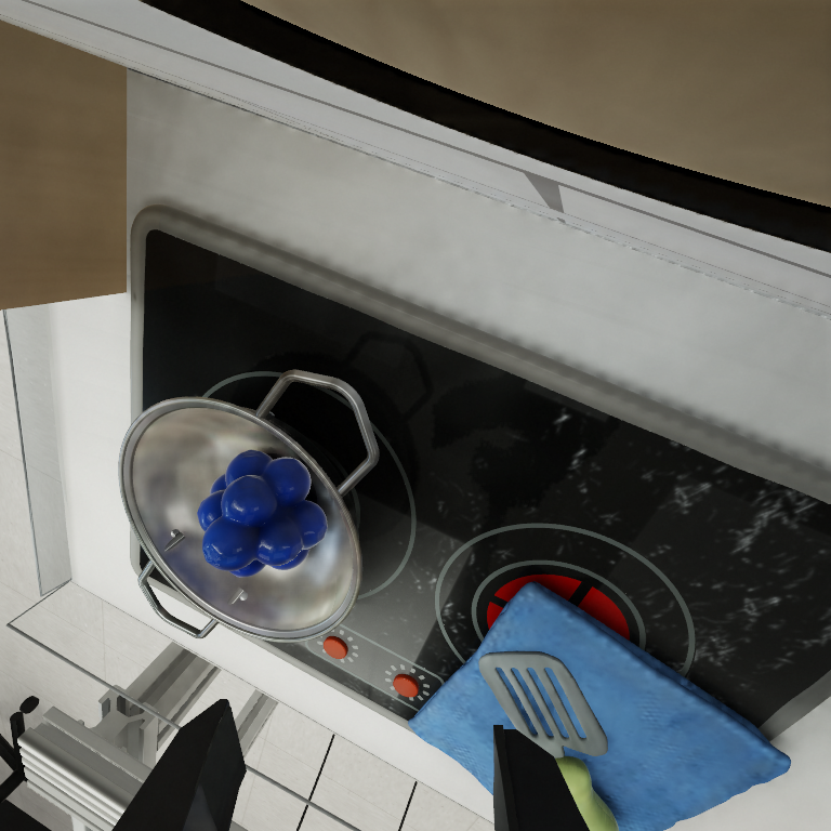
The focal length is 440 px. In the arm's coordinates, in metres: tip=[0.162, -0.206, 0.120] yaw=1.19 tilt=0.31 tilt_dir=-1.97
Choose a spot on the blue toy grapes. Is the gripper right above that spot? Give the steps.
Blue toy grapes: at (269, 522)
Going straight down, the gripper lands at: (450, 531)
Error right in the image ≈ -0.058 m
Error up in the image ≈ 0.009 m
Image right, in the arm's axes = (cos(yaw), sin(yaw)) = (cos(1.19), sin(1.19)) = (0.372, 0.928)
Image up, in the arm's axes = (-sin(yaw), cos(yaw)) = (-0.928, 0.372)
Move = error right · image right + error up · image up = -0.058 · (0.372, 0.928) + 0.009 · (-0.928, 0.372) = (-0.030, -0.050) m
Goal = tip + move = (0.162, -0.206) + (-0.030, -0.050) = (0.132, -0.256) m
Length of the move = √((-0.030)² + (-0.050)²) = 0.058 m
Lined up (within 0.02 m)? 0.058 ≥ 0.02, so no
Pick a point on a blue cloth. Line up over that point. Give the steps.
Blue cloth: at (687, 750)
Going straight down, the gripper lands at: (450, 531)
Error right in the image ≈ 0.091 m
Error up in the image ≈ -0.069 m
Image right, in the arm's axes = (cos(yaw), sin(yaw)) = (cos(1.19), sin(1.19)) = (0.372, 0.928)
Image up, in the arm's axes = (-sin(yaw), cos(yaw)) = (-0.928, 0.372)
Move = error right · image right + error up · image up = 0.091 · (0.372, 0.928) + (-0.069) · (-0.928, 0.372) = (0.098, 0.059) m
Goal = tip + move = (0.162, -0.206) + (0.098, 0.059) = (0.260, -0.147) m
Length of the move = √(0.098² + 0.059²) = 0.114 m
Already lined up (within 0.02 m)? 0.114 ≥ 0.02, so no
